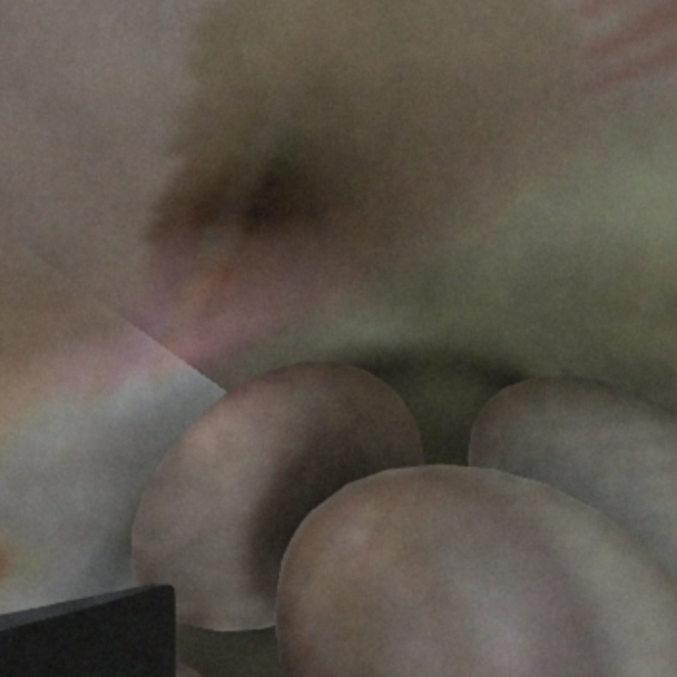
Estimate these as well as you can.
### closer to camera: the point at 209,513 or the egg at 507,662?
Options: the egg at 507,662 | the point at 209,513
the egg at 507,662

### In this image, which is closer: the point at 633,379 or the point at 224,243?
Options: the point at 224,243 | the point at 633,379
the point at 224,243

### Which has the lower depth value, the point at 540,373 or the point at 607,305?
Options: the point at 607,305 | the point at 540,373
the point at 607,305

